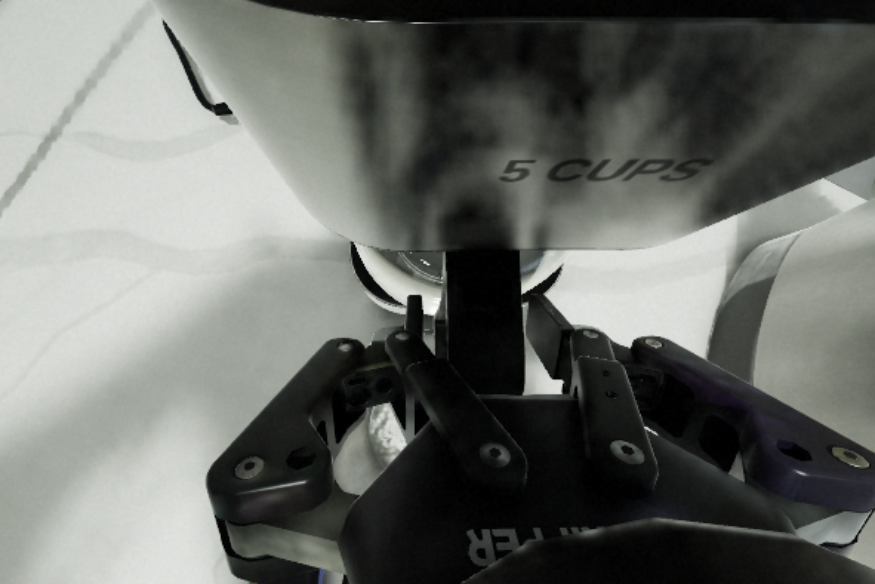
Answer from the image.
the black power cord left/right from fingers - left by 173 mm
forward reach from fingertips to the black power cord - 152 mm
Hand cam up/down from the gripper's centerline for the black power cord - up
